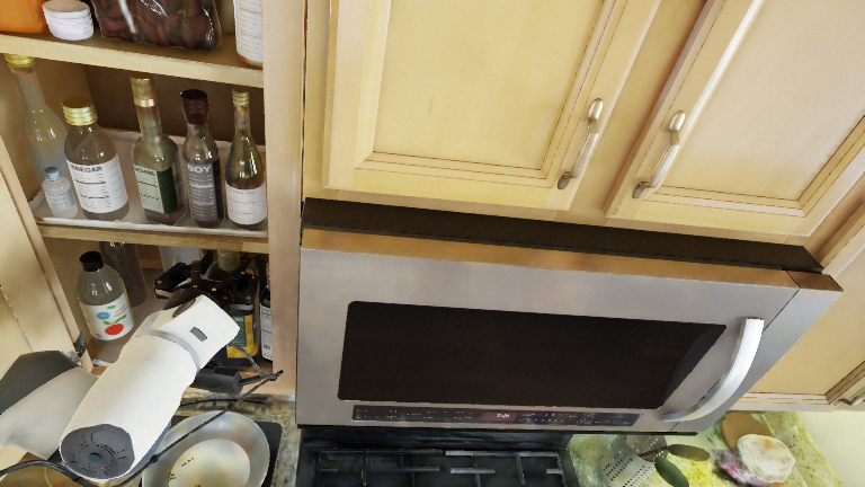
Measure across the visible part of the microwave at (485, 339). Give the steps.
Real size ~ 65.6 cm
Endpoints: (297, 323), (751, 363)
Apparent size = sqrt((751 - 297)**2 + (363 - 323)**2) = 456 px
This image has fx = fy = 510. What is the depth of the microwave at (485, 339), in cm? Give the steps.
Depth = focal length * real size / apparent size = 510 * 65.6 / 456 = 73.4 cm
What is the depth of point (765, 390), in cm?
105.5
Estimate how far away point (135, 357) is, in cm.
56.9
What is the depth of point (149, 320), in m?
0.623
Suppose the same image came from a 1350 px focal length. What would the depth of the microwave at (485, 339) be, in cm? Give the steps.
Depth = focal length * real size / apparent size = 1350 * 65.6 / 456 = 194.2 cm
